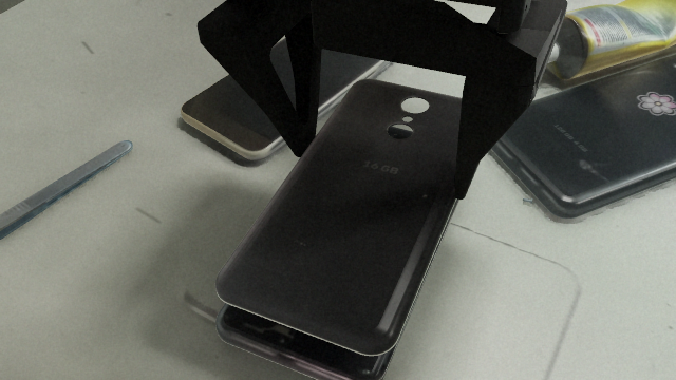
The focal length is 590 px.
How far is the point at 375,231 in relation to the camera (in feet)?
0.746

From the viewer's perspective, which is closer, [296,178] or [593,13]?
[296,178]

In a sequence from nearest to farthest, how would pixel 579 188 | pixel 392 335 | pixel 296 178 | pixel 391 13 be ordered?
pixel 391 13 → pixel 392 335 → pixel 296 178 → pixel 579 188

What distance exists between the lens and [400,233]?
0.226 meters

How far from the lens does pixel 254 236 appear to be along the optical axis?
229 mm

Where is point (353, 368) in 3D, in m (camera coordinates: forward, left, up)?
(0.214, -0.006, -0.065)

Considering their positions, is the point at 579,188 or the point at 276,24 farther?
the point at 579,188

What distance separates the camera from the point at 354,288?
0.209 meters

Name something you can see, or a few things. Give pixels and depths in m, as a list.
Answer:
- dark phone back cover (323, 246): 0.224 m
- grey tweezers (50, 198): 0.292 m

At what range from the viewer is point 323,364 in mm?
216

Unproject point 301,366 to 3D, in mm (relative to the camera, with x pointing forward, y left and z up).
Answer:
(218, 13, -65)

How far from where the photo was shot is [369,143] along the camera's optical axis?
26.4 centimetres

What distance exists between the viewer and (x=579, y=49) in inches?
12.78

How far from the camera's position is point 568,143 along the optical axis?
294 mm

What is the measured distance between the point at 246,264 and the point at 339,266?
3.5cm

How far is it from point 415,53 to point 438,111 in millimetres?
103

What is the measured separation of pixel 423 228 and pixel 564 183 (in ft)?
0.289

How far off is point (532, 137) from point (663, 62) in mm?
109
